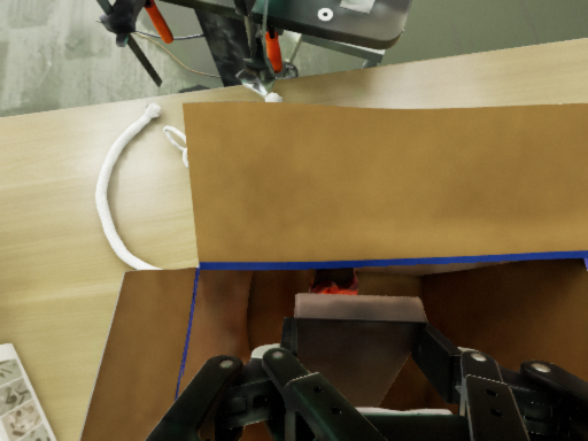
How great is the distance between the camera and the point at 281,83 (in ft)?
1.526

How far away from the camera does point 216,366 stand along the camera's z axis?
0.337 ft

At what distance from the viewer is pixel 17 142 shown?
0.455m

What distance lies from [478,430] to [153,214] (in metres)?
0.437

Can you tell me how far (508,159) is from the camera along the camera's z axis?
15.0 centimetres

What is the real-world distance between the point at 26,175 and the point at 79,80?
1.032 meters

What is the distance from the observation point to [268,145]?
14.4 centimetres

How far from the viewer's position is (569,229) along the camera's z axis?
169 millimetres

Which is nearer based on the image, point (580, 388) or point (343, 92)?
point (580, 388)

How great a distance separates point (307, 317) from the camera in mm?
138

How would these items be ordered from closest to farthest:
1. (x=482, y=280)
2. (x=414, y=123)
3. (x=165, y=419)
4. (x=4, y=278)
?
(x=165, y=419), (x=414, y=123), (x=482, y=280), (x=4, y=278)

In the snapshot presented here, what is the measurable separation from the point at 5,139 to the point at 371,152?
0.586 meters

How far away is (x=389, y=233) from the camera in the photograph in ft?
0.549

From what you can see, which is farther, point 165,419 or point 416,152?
point 416,152

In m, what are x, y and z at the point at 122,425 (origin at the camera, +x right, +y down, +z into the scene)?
(-0.068, 0.081, 0.116)

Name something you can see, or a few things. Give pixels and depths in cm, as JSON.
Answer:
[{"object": "thick white rope", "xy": [118, 144], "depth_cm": 43.6}]

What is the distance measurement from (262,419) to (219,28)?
63.8cm

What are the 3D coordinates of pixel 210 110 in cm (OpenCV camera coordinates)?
(-3.8, -5.1, 13.5)
